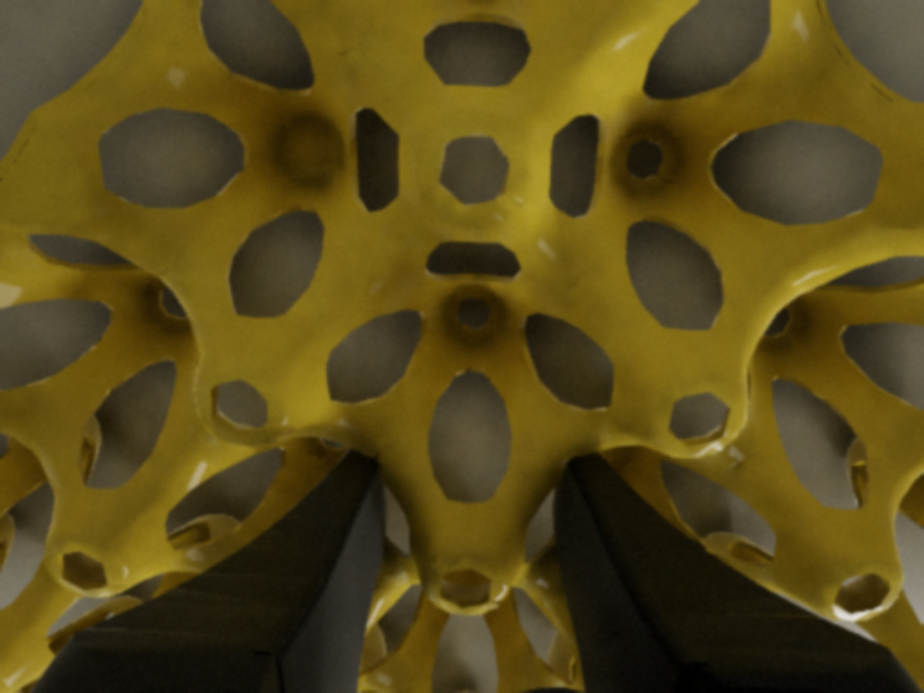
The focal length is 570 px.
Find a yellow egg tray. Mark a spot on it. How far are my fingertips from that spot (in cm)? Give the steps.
Where the fingertips would meet: at (471, 474), depth ~ 12.3 cm
Yellow egg tray: at (110, 556), depth ~ 9.9 cm
Forward = object depth - fingertip depth = 9.9 - 12.3 = -2.4 cm
Right of the fingertips ~ -6.3 cm
Down from the fingertips ~ 0.9 cm
Total distance = sqrt(forward**2 + right**2 + down**2) = sqrt((-2.4)**2 + (-6.3)**2 + 0.9**2) = 6.8 cm
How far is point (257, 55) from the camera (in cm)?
11.0
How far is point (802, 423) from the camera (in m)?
0.140
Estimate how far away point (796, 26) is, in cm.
7.7
